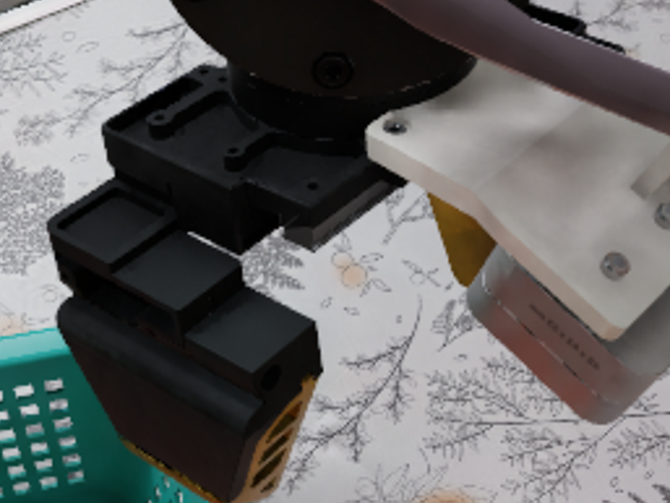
The estimated depth of pixel column 397, row 82 from the camera is 189 millimeters.
Of the two, pixel column 462, row 22 and pixel column 358, row 493, the farther is pixel column 358, row 493.
The range from the camera to pixel column 246, row 394 is 270 millimeters.
The distance from the camera to pixel column 452, row 238 comes out to 382 millimeters.
The camera sees pixel column 413, row 269 at a depth of 607 millimeters.
Judging by eye, pixel column 402, row 345 is 588 millimeters from the camera.
